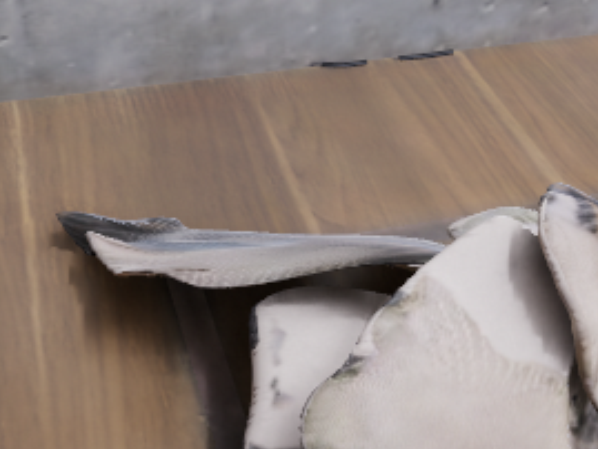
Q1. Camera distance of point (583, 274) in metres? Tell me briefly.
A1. Point (583, 274) appears at a camera distance of 0.437 m.

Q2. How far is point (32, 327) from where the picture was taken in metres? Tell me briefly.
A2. The image puts point (32, 327) at a depth of 0.630 m.

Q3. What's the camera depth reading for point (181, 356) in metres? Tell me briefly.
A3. Point (181, 356) appears at a camera distance of 0.613 m.

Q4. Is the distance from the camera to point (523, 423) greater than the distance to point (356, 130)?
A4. No.

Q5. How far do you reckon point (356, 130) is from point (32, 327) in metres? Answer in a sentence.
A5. A straight line from point (356, 130) to point (32, 327) would be 0.284 m long.

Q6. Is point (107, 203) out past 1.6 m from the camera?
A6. No.

